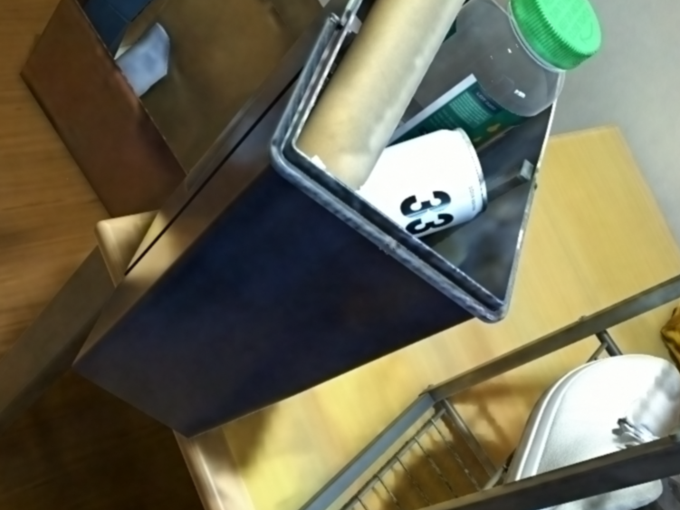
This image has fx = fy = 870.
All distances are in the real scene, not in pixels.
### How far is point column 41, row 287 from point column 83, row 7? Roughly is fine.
0.5 meters.

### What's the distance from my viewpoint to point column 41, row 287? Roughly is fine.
1.5 meters.

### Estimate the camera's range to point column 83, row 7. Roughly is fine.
1.6 meters.

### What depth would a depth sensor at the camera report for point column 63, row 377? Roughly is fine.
1.5 meters.

